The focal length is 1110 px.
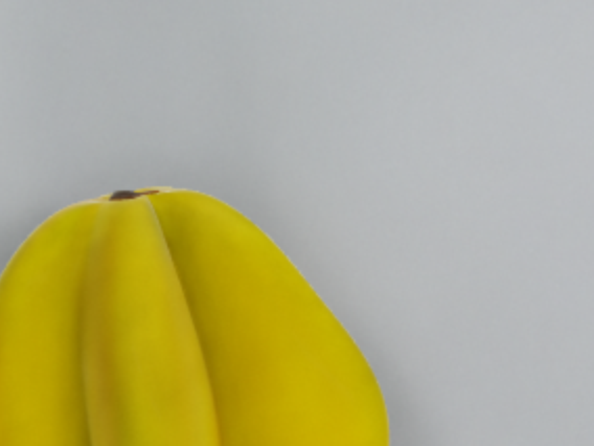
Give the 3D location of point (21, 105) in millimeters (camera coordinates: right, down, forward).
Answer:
(-63, -27, 252)

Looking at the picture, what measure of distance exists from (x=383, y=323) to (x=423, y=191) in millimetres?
32

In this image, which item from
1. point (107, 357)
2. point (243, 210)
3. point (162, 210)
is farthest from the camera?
point (243, 210)

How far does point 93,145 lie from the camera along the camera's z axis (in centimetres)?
25.3

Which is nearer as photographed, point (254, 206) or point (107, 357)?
point (107, 357)

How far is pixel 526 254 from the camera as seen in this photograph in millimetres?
257

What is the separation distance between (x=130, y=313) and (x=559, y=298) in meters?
0.114

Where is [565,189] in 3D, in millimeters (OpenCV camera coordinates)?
(62, -8, 259)

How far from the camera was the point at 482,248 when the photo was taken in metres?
0.257

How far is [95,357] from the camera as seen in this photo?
189mm

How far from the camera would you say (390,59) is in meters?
0.258

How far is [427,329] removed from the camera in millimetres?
255

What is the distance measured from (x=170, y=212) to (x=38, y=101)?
63mm

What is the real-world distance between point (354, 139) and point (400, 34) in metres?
0.026

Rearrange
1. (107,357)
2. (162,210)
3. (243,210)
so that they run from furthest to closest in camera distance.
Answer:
(243,210) → (162,210) → (107,357)

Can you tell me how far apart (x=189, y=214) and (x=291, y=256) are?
0.173 ft

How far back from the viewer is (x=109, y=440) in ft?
0.608

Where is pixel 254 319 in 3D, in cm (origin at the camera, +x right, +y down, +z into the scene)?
(-0.8, 1.8, 20.4)

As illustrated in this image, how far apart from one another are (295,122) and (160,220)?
0.197ft

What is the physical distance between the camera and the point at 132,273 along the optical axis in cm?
18.9

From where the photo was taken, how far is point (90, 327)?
0.629 ft

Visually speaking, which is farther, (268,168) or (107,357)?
(268,168)
